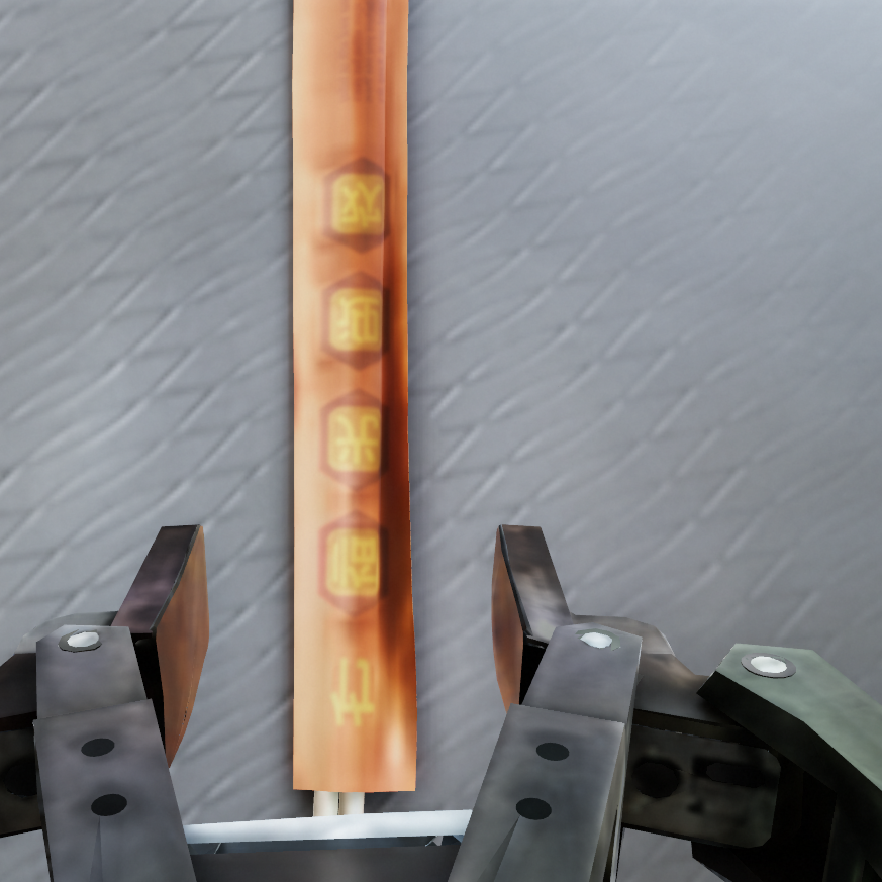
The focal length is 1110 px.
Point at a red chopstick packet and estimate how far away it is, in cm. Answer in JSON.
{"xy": [365, 703], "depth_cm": 22.7}
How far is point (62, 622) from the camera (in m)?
0.148
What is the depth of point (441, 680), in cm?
23.4
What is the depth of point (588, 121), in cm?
25.5
